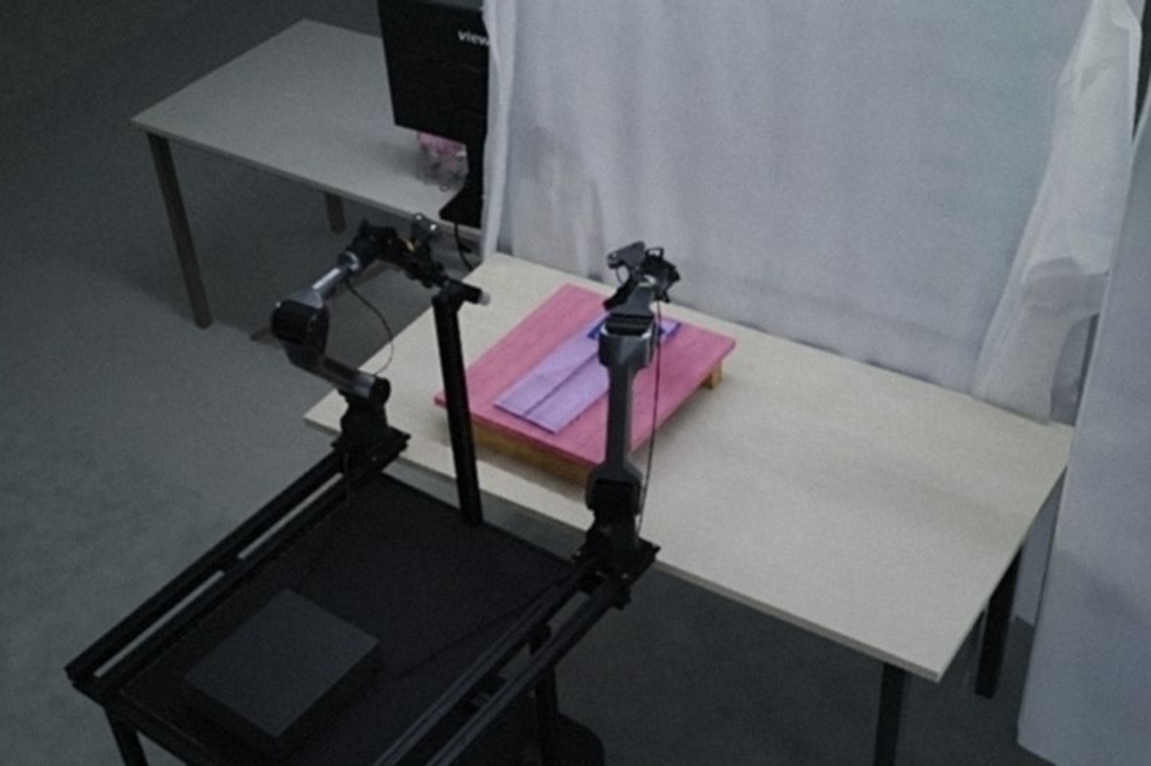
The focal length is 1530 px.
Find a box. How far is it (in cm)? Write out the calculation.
Pixel: (292, 696)
Endpoints: (224, 728), (340, 618)
Apparent size = sqrt((340 - 224)^2 + (728 - 618)^2) = 160 px
Real size: about 27.1 cm
Depth = focal length * real size / apparent size = 1530 * 27.1 / 160 = 259.1 cm
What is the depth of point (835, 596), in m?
2.69
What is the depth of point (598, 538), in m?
2.71
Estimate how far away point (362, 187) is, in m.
3.98
